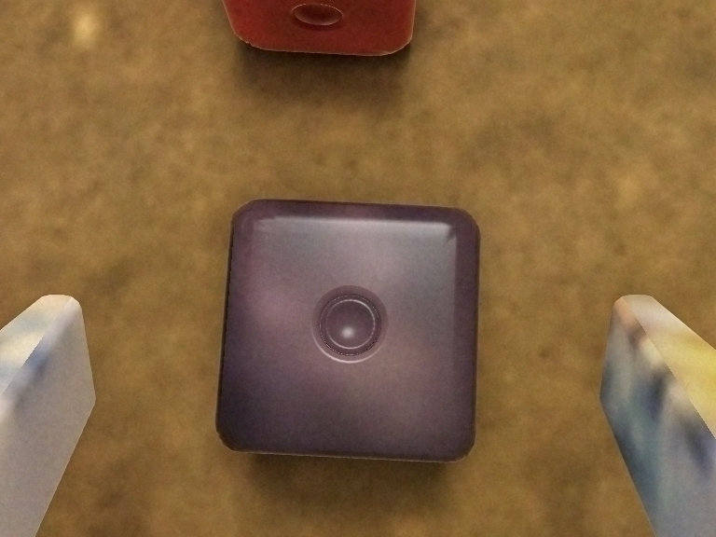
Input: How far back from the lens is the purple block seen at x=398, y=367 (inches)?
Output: ~4.5 in
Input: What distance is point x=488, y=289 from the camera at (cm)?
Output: ~15.3 cm
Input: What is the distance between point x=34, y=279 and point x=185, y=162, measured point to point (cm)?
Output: ~3.5 cm
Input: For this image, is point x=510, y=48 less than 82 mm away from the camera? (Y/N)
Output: N
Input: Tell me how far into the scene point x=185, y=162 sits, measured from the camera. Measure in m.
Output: ~0.158 m
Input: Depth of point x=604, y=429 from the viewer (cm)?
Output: ~14.9 cm
